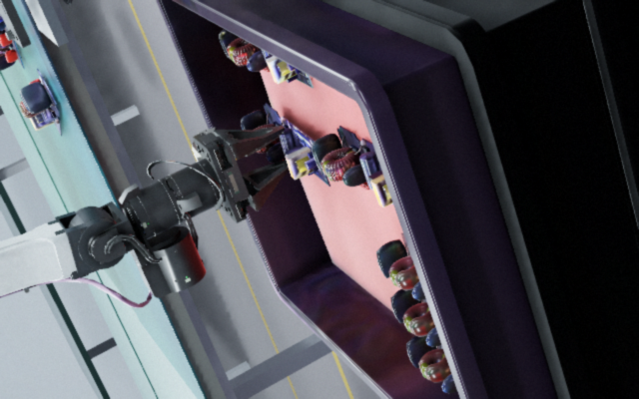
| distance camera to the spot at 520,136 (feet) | 4 |
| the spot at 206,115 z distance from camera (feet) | 5 |
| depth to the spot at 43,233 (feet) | 5 |
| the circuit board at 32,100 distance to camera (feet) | 6 |
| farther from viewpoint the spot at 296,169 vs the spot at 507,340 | spot at 296,169 |
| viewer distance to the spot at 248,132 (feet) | 5 |
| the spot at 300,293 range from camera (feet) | 6 |
